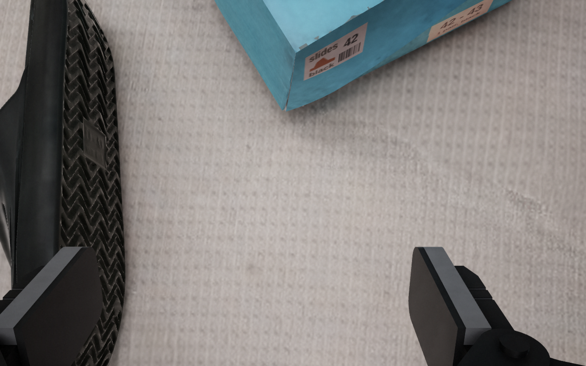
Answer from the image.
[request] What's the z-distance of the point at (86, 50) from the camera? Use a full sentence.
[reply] Judging by eye, the point at (86, 50) is 326 mm from the camera.
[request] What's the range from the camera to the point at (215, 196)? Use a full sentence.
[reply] The camera's distance to the point at (215, 196) comes out to 367 mm.
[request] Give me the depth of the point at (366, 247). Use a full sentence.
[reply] The camera is separated from the point at (366, 247) by 358 mm.
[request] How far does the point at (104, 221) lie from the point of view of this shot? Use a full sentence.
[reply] Measured from the camera, the point at (104, 221) is 328 mm away.
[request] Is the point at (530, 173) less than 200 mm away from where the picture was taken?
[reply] No
